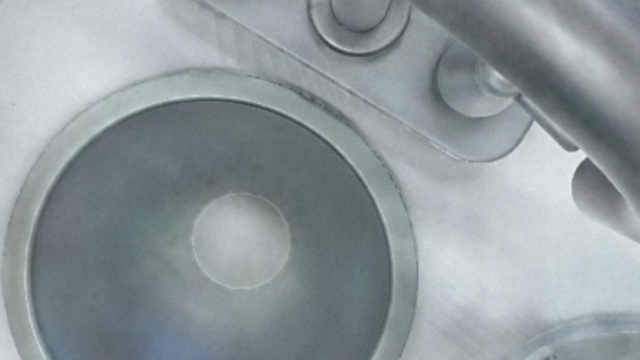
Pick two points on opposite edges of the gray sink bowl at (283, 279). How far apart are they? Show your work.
Actual size ≈ 16.3 cm
Edge pixels: (10, 330), (399, 193)
Size in pixels = sqrt((399 - 10)^2 + (330 - 193)^2) = 412 px
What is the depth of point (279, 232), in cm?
29.9
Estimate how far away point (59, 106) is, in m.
0.23
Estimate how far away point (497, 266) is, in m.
0.24
